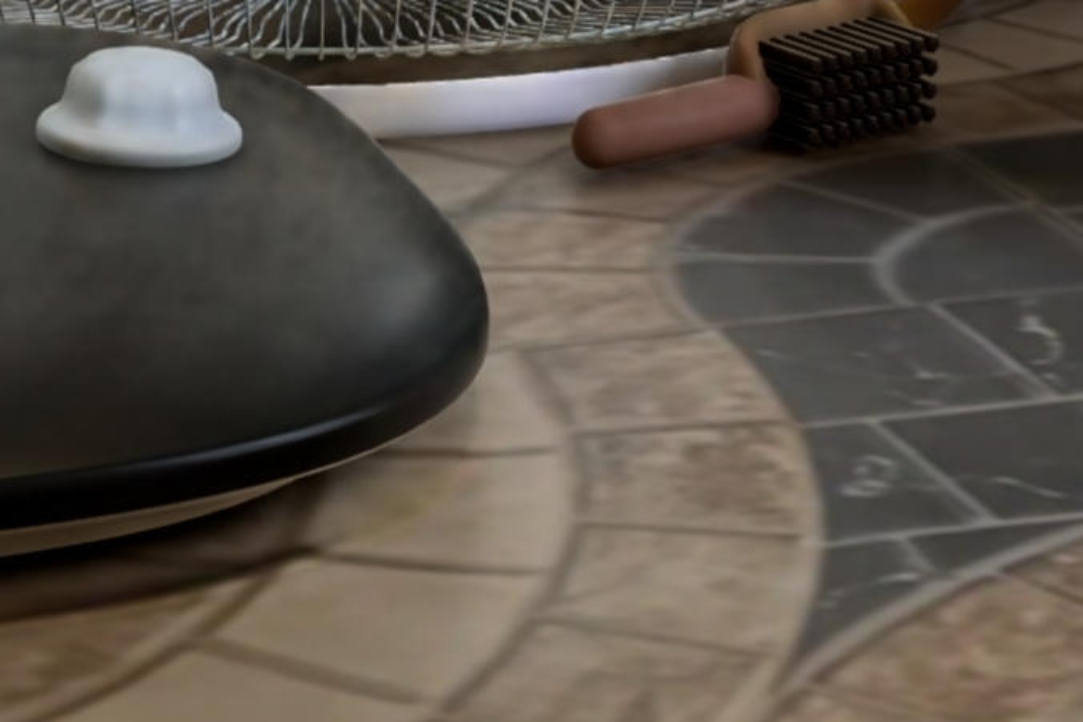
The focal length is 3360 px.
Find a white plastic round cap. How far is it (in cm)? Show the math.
Pixel: (104, 125)
Edge pixels: (51, 107), (219, 107)
Apparent span = 219 - 51 = 168 px
Real span ~ 4.1 cm
Depth = focal length * real span / apparent span = 3360 * 4.1 / 168 = 82.0 cm
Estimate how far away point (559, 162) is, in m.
0.944
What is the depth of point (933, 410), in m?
0.768
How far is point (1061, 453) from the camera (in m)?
0.744
